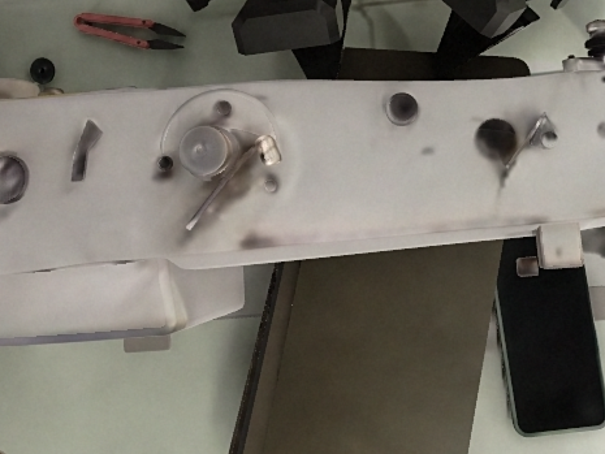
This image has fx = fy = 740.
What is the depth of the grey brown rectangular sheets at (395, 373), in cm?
51.7
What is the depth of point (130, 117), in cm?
41.5
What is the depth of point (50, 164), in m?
0.413
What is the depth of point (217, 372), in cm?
61.2
